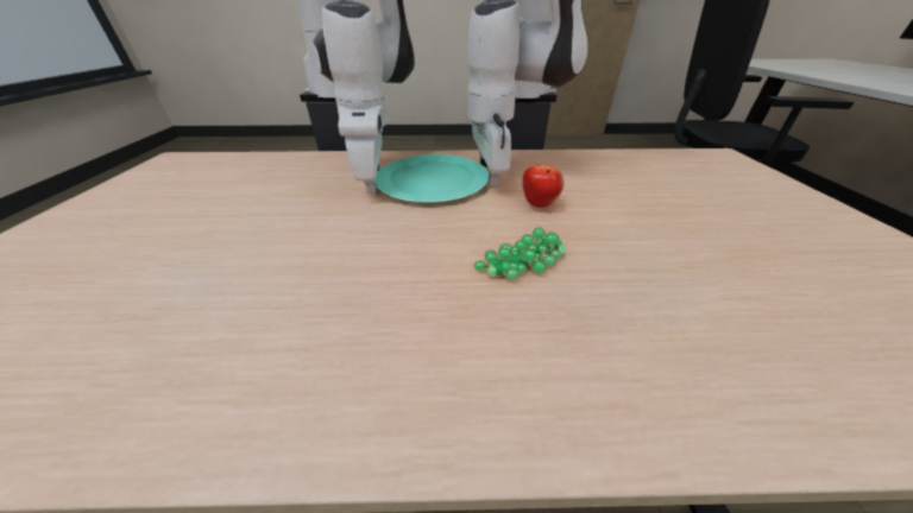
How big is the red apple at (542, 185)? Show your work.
Real span: about 7.2 cm
Endpoints: (523, 190), (564, 181)
Span in pixels = sqrt((564 - 523)^2 + (190 - 181)^2) = 42 px
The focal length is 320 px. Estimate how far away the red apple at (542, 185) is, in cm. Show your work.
Distance from the camera = focal length * real span / span in pixels = 320 * 7.2 / 42 = 54.9 cm
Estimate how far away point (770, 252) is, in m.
0.48
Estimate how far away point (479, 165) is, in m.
0.72
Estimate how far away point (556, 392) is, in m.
0.31
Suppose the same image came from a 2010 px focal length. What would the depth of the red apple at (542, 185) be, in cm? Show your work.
Distance from the camera = focal length * real span / span in pixels = 2010 * 7.2 / 42 = 344.6 cm
